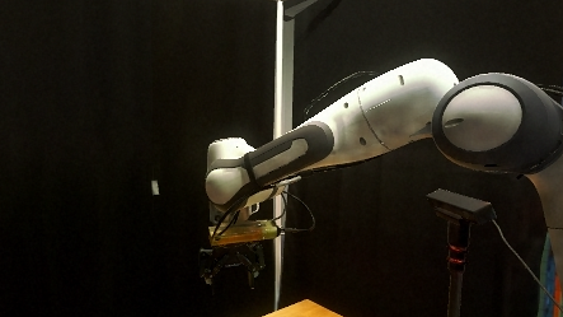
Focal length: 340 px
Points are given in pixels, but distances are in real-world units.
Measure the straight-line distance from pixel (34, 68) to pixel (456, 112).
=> 101.7 centimetres
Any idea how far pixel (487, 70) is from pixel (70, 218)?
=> 131.7 centimetres
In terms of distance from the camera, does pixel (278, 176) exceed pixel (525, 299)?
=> no
